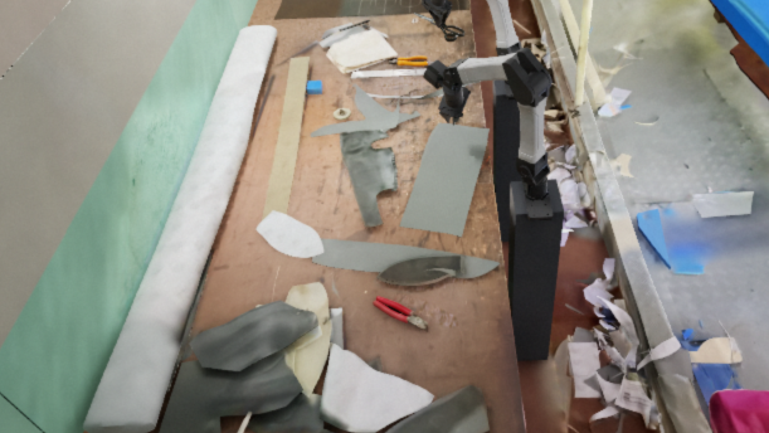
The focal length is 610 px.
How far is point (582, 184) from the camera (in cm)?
293.9
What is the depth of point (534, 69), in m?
1.582
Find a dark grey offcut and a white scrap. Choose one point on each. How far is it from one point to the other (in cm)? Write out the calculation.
Dark grey offcut: at (269, 389), depth ≈ 141.7 cm
White scrap: at (342, 394), depth ≈ 139.8 cm
Offset across the image ≈ 17.1 cm
Depth offset = 141.7 - 139.8 = 1.9 cm
Distance = √(offset across the image² + depth offset²) = √(17.1² + 1.9²) = 17.2 cm
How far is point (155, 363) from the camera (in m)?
1.451
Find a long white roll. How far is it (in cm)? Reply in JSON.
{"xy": [121, 404], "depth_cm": 137.3}
